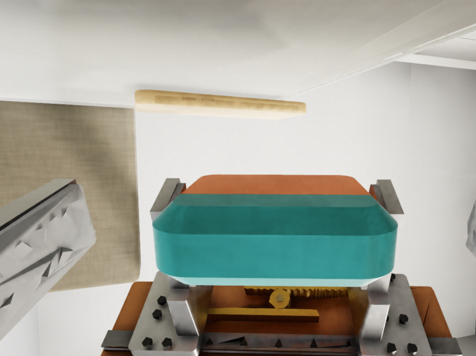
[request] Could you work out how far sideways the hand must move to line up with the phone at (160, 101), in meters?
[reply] left 0.095
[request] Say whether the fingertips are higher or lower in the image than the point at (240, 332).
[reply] higher
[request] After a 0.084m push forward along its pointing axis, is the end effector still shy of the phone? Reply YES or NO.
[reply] YES
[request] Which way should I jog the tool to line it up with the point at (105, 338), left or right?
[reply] left
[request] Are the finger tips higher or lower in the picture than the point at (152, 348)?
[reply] higher
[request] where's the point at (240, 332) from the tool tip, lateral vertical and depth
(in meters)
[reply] left 0.018 / down 0.086 / forward 0.043
